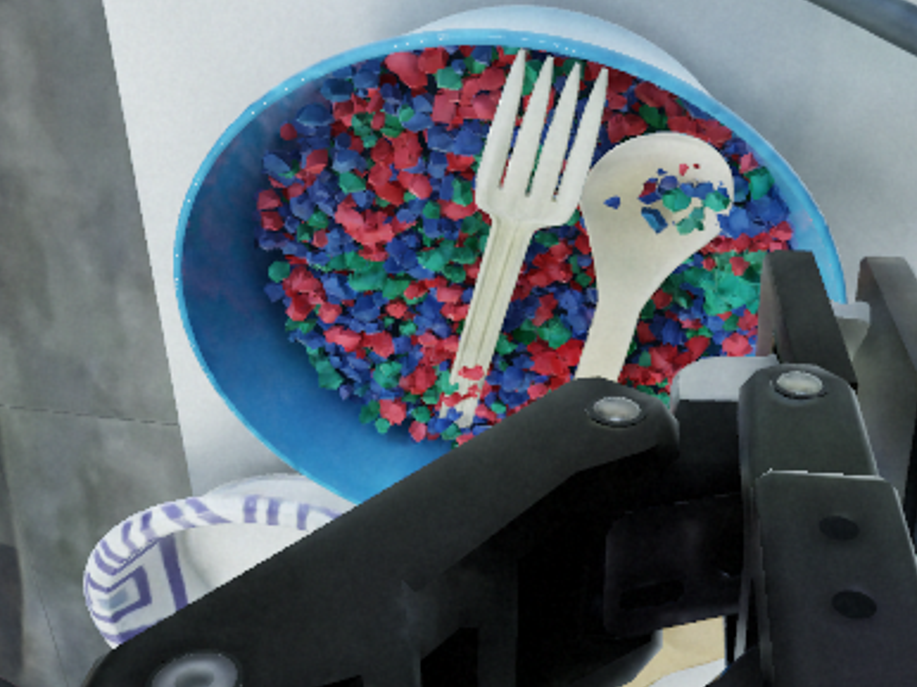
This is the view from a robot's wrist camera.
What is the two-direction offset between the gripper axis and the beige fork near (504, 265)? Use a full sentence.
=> It's 61 mm left and 56 mm down in the gripper's frame.
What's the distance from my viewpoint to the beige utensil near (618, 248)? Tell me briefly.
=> Close to 340 mm.
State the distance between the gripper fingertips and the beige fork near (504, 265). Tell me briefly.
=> It measures 171 mm.
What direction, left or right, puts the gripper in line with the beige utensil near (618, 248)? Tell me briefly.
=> Left, no doubt.
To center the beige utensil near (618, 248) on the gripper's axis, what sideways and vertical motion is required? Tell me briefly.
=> Go 31 mm left and 55 mm down.
